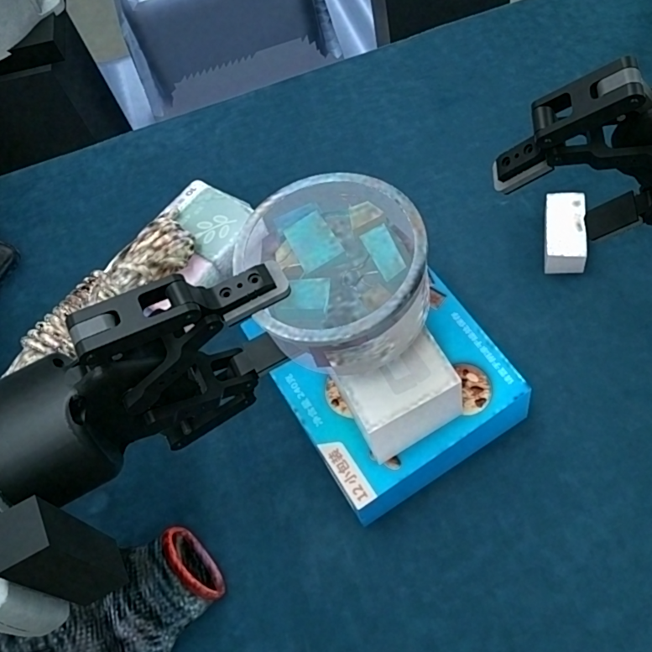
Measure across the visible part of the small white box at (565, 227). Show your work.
Physical size ~ 6.4 cm
Edges: (565, 193), (565, 272)
Apparent size = 272 - 193 = 79 px
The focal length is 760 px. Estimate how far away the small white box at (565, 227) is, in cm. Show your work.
Depth = focal length * physical size / apparent size = 760 * 6.4 / 79 = 61.6 cm
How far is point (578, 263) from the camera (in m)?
0.59
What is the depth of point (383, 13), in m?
0.87
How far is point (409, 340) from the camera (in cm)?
43.1
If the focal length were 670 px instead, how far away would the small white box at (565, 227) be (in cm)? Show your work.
Depth = focal length * physical size / apparent size = 670 * 6.4 / 79 = 54.3 cm
